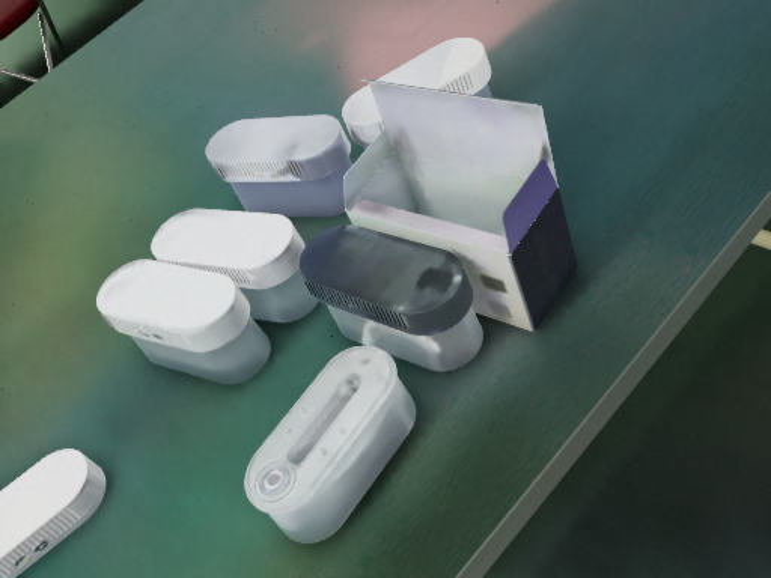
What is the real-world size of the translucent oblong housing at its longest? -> Approx. 14.9 centimetres
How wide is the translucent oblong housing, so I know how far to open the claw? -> Approx. 9.0 centimetres
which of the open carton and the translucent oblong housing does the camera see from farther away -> The open carton
